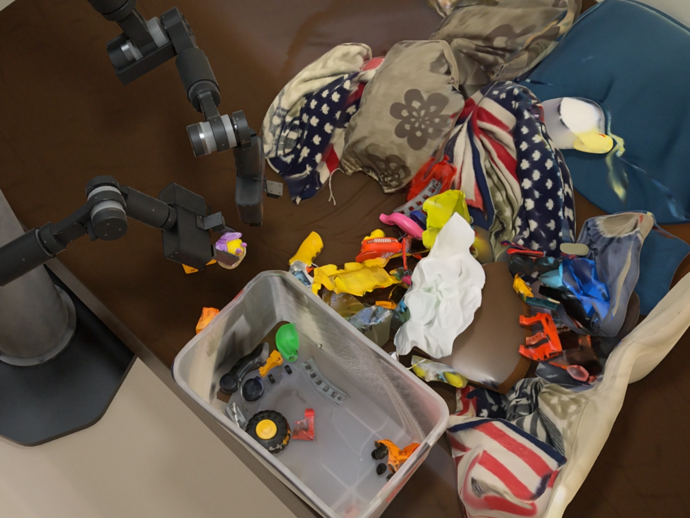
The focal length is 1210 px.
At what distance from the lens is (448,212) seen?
247.7 cm

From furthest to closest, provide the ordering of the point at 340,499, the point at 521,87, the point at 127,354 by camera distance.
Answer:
the point at 127,354 > the point at 521,87 > the point at 340,499

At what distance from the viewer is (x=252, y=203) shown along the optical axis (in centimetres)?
219.6

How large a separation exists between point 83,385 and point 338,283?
709 mm

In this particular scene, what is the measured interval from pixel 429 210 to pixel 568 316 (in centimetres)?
38.3

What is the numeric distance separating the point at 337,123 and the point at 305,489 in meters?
0.815

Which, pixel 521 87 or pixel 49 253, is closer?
pixel 49 253

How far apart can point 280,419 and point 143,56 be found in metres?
0.729

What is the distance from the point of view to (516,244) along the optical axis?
235.5cm

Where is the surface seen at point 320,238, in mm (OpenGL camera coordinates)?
(-50, 42, -2473)

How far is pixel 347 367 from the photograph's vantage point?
2.336 metres

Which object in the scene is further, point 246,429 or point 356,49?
point 356,49

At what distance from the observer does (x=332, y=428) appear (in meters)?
2.302

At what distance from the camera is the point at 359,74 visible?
253.8 centimetres

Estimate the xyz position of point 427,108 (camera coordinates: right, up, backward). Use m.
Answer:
(0.166, 0.302, -2.441)

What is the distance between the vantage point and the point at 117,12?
2.206 m

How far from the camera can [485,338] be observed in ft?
7.496
